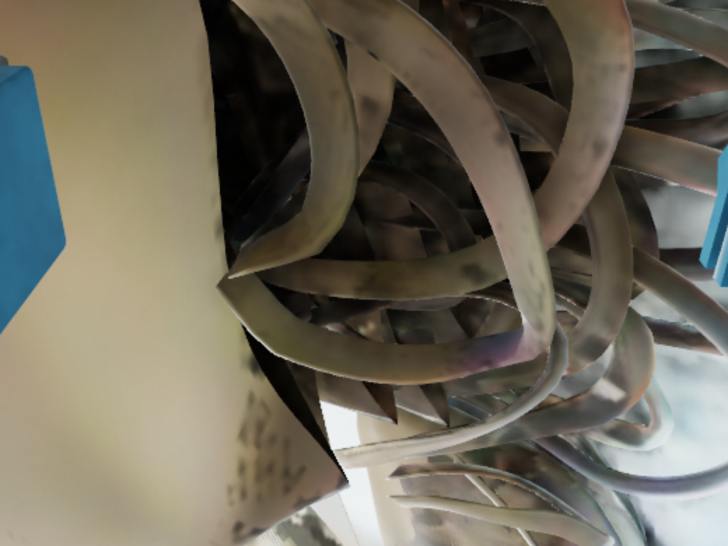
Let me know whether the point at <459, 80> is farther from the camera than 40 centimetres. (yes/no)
No
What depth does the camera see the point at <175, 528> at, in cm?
Approximately 34.3 centimetres
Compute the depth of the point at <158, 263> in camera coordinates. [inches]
Approximately 10.4 inches
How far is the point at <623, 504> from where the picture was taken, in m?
Approximately 0.535 metres
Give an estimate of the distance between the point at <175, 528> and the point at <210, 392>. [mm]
Approximately 85 millimetres
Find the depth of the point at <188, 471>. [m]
Approximately 0.324 metres
